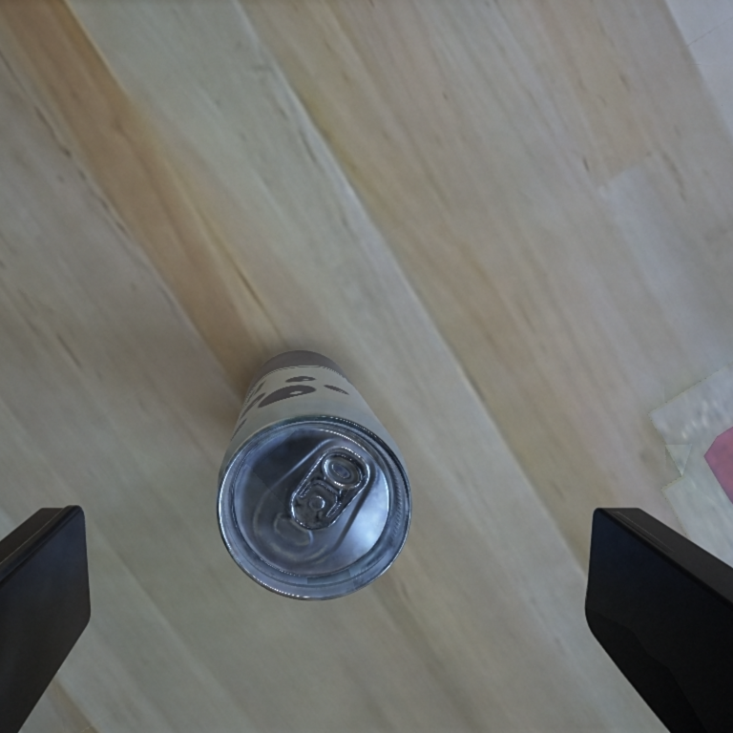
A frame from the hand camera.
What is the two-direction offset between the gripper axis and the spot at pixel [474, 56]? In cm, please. You'd move 7.7 centimetres right and 15.5 centimetres up.
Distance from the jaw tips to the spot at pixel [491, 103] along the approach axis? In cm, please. That'd be 16.8 centimetres.
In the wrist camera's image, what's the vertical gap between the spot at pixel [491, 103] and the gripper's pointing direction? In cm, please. Go 13.5 centimetres up.
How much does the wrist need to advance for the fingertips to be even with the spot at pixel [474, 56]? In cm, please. Still 16.7 centimetres.
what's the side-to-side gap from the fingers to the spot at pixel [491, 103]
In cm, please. Probably 8.6 centimetres right.
